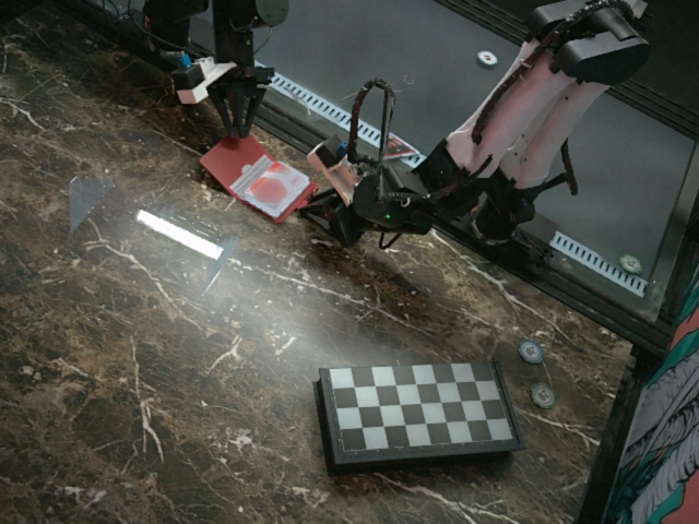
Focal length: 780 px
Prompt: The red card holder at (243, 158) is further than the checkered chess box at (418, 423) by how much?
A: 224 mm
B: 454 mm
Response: A

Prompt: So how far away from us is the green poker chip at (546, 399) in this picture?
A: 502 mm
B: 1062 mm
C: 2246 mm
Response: B

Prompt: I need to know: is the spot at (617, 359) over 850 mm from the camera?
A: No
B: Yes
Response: B

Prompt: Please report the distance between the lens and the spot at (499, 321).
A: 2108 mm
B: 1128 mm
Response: B

